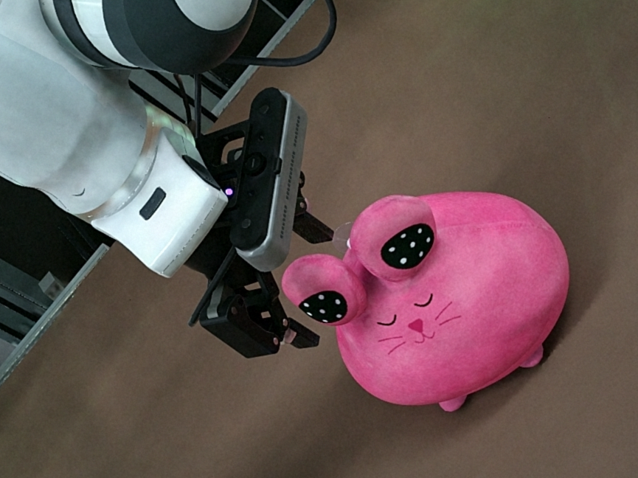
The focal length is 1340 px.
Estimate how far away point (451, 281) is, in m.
0.991
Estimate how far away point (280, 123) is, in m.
0.862
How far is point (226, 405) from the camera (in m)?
1.266
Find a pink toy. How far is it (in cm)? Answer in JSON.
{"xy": [436, 279], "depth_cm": 98.9}
